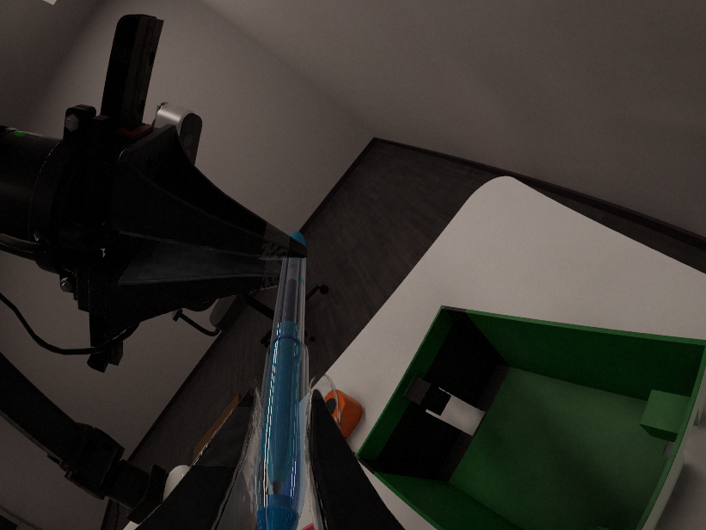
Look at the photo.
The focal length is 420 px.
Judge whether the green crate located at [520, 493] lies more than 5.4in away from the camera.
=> yes
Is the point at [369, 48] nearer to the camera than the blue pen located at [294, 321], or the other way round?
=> The blue pen located at [294, 321] is the nearer one.
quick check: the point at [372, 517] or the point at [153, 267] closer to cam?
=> That would be the point at [372, 517].
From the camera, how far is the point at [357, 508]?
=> Approximately 2.6in.
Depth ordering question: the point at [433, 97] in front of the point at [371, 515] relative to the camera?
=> no
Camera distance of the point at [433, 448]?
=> The point at [433, 448] sits about 11.1in away.
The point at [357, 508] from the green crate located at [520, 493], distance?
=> ~8.2in
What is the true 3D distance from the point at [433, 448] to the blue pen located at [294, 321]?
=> It's about 8.0in.
